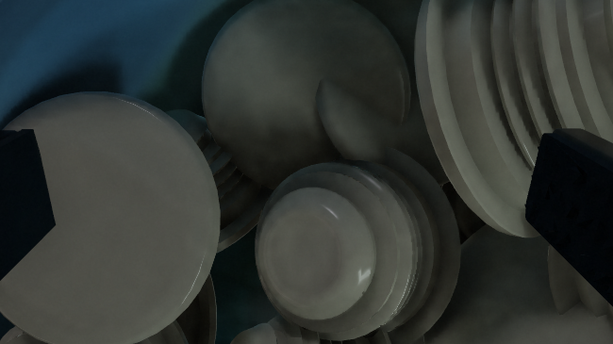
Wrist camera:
### The surface at (327, 303): still ahead of the fingertips after they advance 2 centimeters in the direction they face? (yes/no)
Yes.

### Say the depth of the surface at (52, 299).
15.2 centimeters.

### To get my fingers lined up with the surface at (52, 299), which way and how far do I move sideways?
7.7 centimeters left.

### What's the sideways correction so the jaws line up with the surface at (327, 303)?
Just about 1.2 centimeters right.

### What is the vertical displacement of the surface at (52, 299) from the gripper axis in the tool frame?
Target offset 5.7 centimeters down.

